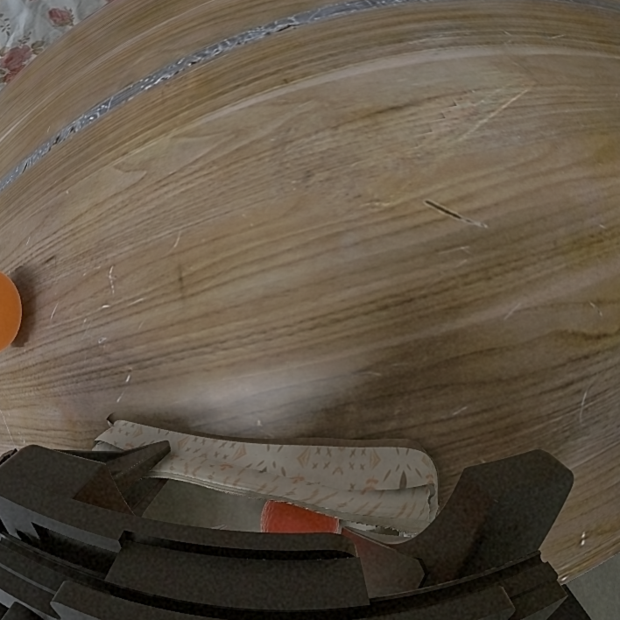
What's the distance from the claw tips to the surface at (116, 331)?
6.5 inches
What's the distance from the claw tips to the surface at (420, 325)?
4.9 inches
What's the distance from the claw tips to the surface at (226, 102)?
10.5 inches
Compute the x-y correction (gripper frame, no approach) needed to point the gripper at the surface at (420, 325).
right 2.7 inches, up 3.5 inches
